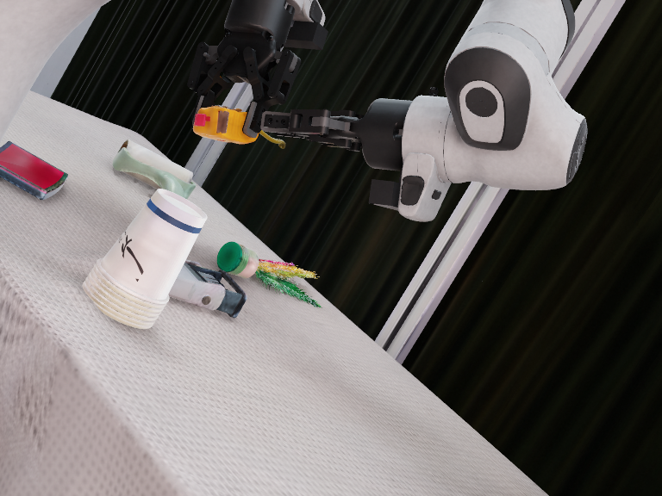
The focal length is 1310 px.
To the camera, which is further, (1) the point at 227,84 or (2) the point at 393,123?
(1) the point at 227,84

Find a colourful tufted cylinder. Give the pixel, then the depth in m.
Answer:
(231, 257), 1.541 m

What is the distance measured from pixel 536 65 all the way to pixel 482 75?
56 mm

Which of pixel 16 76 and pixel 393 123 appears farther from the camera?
pixel 393 123

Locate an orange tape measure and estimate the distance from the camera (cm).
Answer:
(223, 131), 147.2 cm

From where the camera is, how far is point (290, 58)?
4.916 feet

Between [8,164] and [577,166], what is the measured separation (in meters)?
0.60

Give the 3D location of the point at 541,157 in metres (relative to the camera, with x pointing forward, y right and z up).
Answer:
(1.286, 0.207, 0.089)

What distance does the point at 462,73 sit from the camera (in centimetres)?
124.9

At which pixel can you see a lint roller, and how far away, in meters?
[165, 170], 1.730 meters

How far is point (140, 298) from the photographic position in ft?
3.85

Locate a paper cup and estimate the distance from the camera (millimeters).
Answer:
(140, 266), 1170 millimeters

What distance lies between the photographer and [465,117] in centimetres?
127.0

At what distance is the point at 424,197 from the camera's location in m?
1.35

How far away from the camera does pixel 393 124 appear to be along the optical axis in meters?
1.35

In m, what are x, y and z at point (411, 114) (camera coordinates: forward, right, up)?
(1.344, 0.083, 0.137)

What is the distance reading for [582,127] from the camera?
1.31m

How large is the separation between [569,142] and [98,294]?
475mm

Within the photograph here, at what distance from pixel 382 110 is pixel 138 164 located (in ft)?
1.44

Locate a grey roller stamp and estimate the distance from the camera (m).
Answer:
(202, 293), 1.349 m

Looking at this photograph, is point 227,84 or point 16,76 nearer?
point 16,76

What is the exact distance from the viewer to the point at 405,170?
53.05 inches
